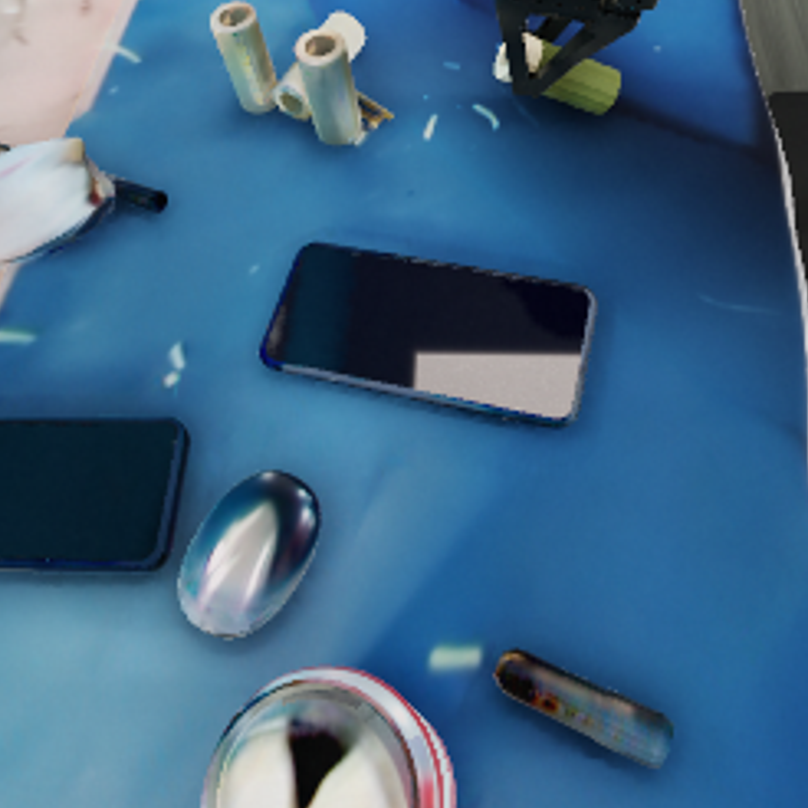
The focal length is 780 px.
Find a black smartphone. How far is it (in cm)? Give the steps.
Pixel: (77, 471)
Edge pixels: (13, 417), (13, 570)
Span in the image = 570 - 417 = 153 px
Physical span ≈ 7.3 cm
Depth = focal length * physical span / span in the image = 780 * 7.3 / 153 = 37.2 cm
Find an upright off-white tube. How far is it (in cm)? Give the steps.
Pixel: (241, 41)
Edge pixels: (227, 3), (263, 111)
Span in the image = sqrt((263 - 227)^2 + (111 - 3)^2) = 114 px
Physical span ≈ 6.3 cm
Depth = focal length * physical span / span in the image = 780 * 6.3 / 114 = 43.1 cm
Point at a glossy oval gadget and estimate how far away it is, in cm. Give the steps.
Pixel: (270, 507)
Edge pixels: (203, 630), (296, 476)
Span in the image = sqrt((296 - 203)^2 + (630 - 476)^2) = 180 px
Physical span ≈ 7.0 cm
Depth = focal length * physical span / span in the image = 780 * 7.0 / 180 = 30.3 cm
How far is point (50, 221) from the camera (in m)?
0.44
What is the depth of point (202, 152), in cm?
46.9
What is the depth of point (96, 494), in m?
0.35
